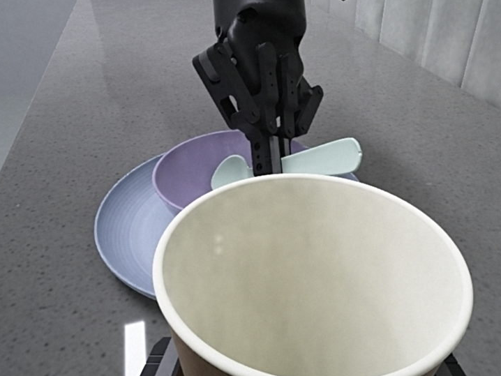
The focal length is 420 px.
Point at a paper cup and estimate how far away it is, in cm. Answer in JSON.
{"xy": [261, 289], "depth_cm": 17.7}
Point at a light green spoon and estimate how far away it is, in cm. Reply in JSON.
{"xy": [342, 155], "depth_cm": 28.1}
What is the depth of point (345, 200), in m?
0.157
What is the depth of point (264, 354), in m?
0.196
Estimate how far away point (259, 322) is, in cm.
18.5
